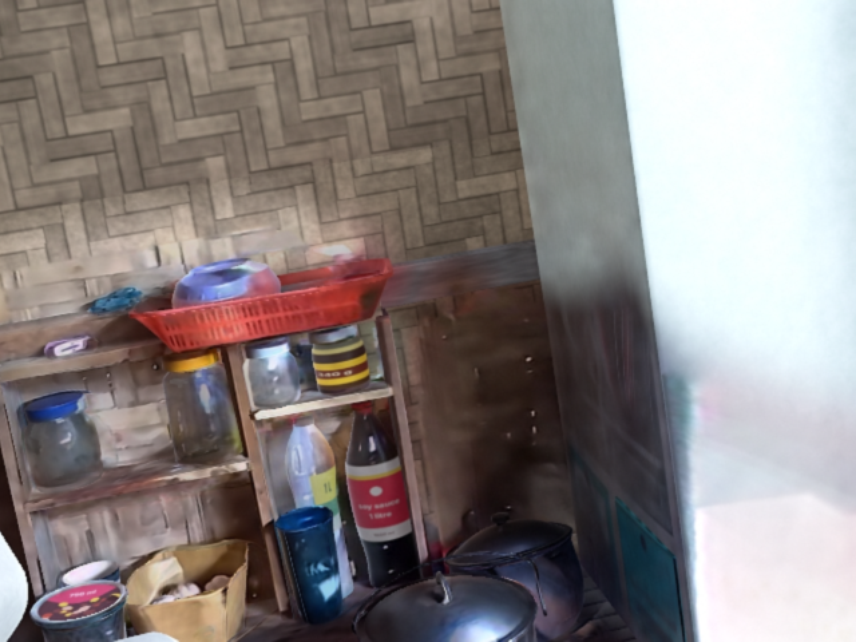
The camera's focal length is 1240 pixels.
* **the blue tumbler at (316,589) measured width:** 0.2 feet.
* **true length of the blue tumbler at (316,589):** 0.5 feet.
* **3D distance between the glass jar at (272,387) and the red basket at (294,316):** 0.4 feet.
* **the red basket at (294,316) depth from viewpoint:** 5.1 feet.
